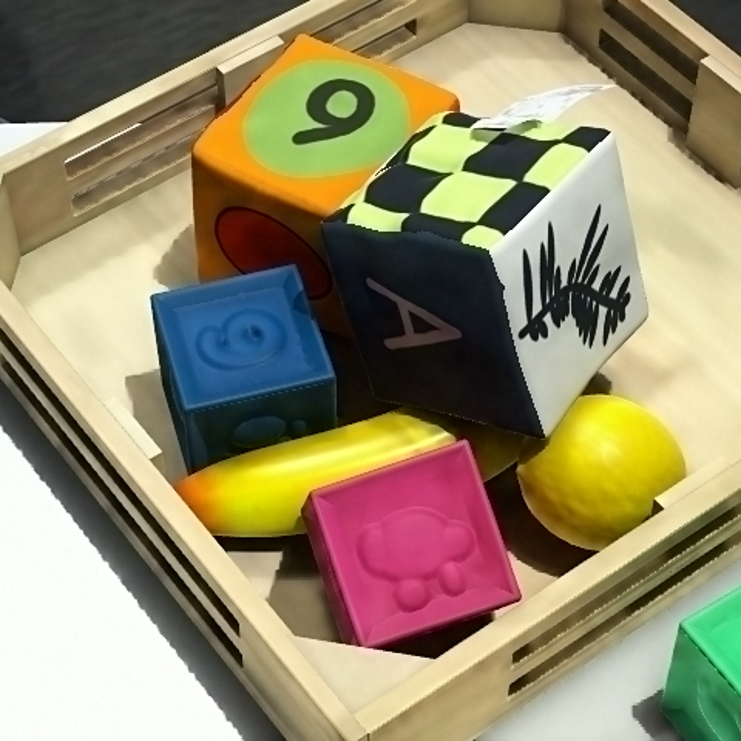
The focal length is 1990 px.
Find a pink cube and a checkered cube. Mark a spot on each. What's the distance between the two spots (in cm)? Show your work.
Pink cube: pixel (405, 541), depth ≈ 63.1 cm
Checkered cube: pixel (494, 269), depth ≈ 62.8 cm
Difference across the image ≈ 9.0 cm
Depth difference = 63.1 - 62.8 = 0.3 cm
Straight-line distance = √(difference across the image² + depth difference²) = √(9.0² + 0.3²) = 9.0 cm
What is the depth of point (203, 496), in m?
0.690
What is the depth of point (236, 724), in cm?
66.7
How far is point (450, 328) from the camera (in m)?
0.652
